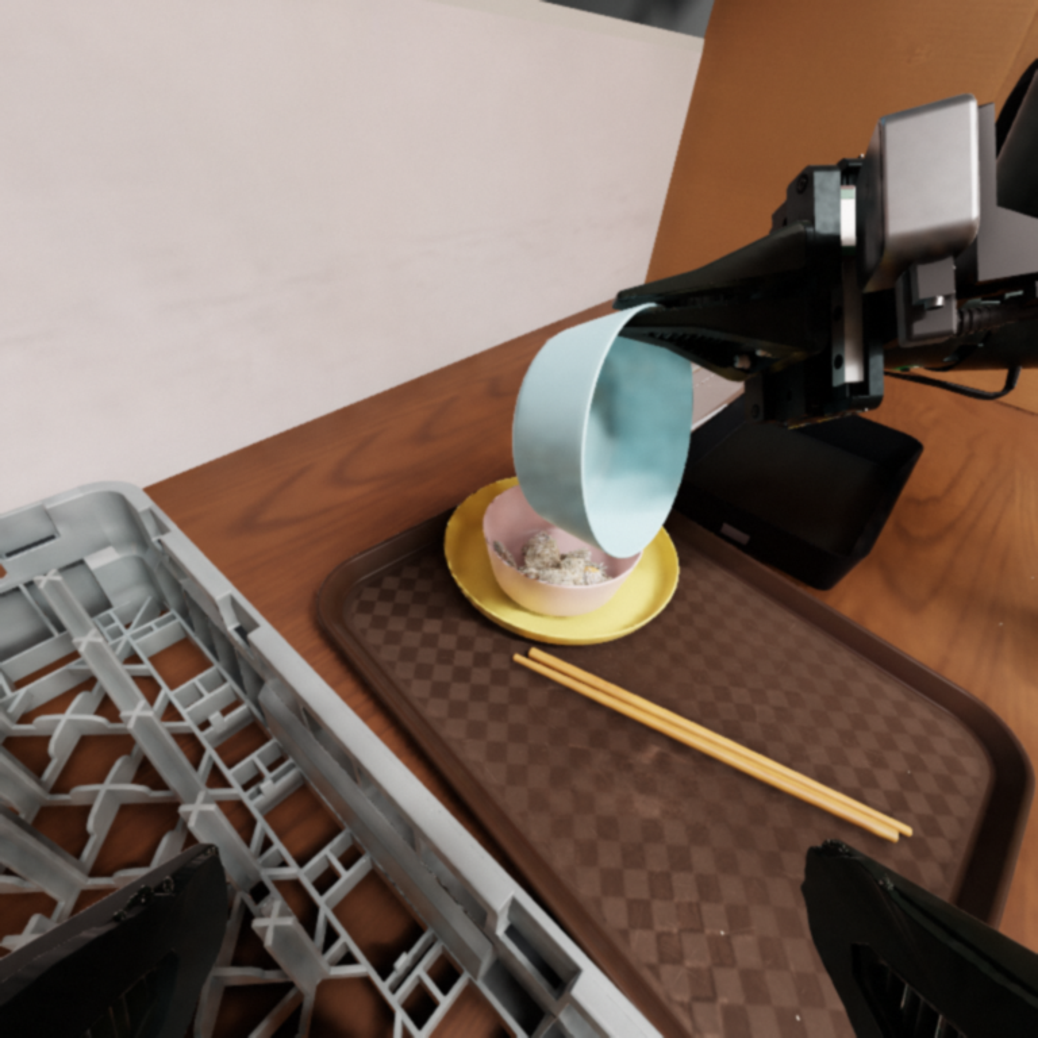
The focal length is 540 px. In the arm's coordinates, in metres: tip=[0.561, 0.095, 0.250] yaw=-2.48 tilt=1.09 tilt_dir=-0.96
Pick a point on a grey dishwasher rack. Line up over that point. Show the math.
Grey dishwasher rack: at (137, 564)
Spot straight below the gripper: below the image
Error right in the image ≈ -0.234 m
Error up in the image ≈ 0.219 m
Image right, in the arm's axes = (cos(yaw), sin(yaw)) = (cos(-2.48), sin(-2.48)) = (-0.789, -0.614)
Image up, in the arm's axes = (-sin(yaw), cos(yaw)) = (0.614, -0.789)
Move = error right · image right + error up · image up = -0.234 · (-0.789, -0.614) + 0.219 · (0.614, -0.789) = (0.319, -0.029) m
New position = tip + move = (0.561, 0.095) + (0.319, -0.029) = (0.880, 0.066) m
Distance to move = √(0.319² + (-0.029)²) = 0.320 m
Lined up before the move (within 0.02 m)? 0.320 ≥ 0.02, so no
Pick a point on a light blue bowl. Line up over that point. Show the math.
Light blue bowl: at (608, 484)
Spot straight below the gripper: below the image
Error right in the image ≈ 0.060 m
Error up in the image ≈ 0.226 m
Image right, in the arm's axes = (cos(yaw), sin(yaw)) = (cos(-2.48), sin(-2.48)) = (-0.789, -0.614)
Image up, in the arm's axes = (-sin(yaw), cos(yaw)) = (0.614, -0.789)
Move = error right · image right + error up · image up = 0.060 · (-0.789, -0.614) + 0.226 · (0.614, -0.789) = (0.091, -0.215) m
New position = tip + move = (0.561, 0.095) + (0.091, -0.215) = (0.652, -0.120) m
Distance to move = √(0.091² + (-0.215)²) = 0.233 m
Lined up before the move (within 0.02 m)? 0.233 ≥ 0.02, so no
